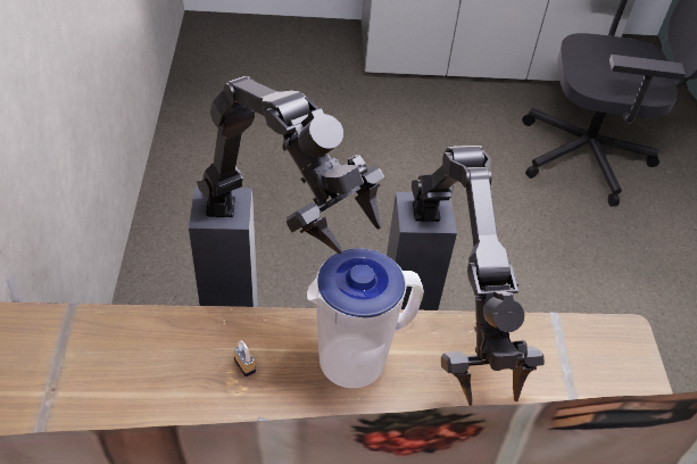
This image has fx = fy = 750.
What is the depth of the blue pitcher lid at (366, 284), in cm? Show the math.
Actual span ≈ 15.6 cm
Edge pixels: (320, 269), (402, 296)
Span in the image = √((402 − 320)² + (296 − 269)²) = 86 px
Distance = focal length × actual span / span in the image = 750 × 15.6 / 86 = 136.0 cm
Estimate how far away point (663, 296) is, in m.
2.918
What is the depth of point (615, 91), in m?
2.960
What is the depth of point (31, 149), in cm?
191.1
